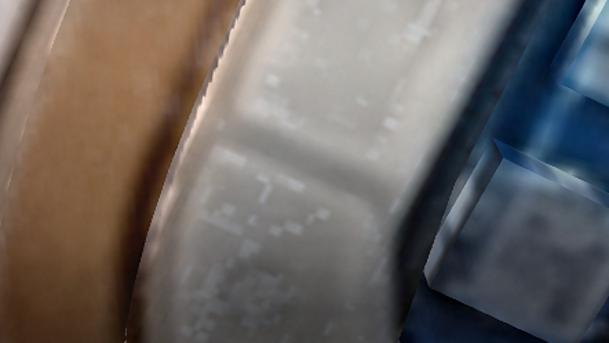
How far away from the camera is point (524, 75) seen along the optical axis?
0.269 feet

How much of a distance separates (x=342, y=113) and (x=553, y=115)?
0.048 ft

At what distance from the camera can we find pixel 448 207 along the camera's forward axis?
8.4 cm

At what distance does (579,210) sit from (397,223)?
0.037 feet

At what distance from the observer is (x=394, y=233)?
76mm

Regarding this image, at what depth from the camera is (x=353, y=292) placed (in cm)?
7.7

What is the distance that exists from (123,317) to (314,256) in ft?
0.034

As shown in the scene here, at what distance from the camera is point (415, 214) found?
0.249 feet

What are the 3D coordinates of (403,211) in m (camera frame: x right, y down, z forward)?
(0.005, 0.002, 0.076)

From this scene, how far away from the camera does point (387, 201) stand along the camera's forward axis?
76 millimetres

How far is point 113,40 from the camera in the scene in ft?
0.234

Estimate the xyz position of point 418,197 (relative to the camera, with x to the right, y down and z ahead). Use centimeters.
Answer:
(0.6, 0.1, 7.6)

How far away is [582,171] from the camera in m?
0.084

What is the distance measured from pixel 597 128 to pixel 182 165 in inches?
0.94

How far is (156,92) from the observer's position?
7.2 centimetres

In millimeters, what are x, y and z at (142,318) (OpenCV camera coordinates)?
(-8, 8, 77)
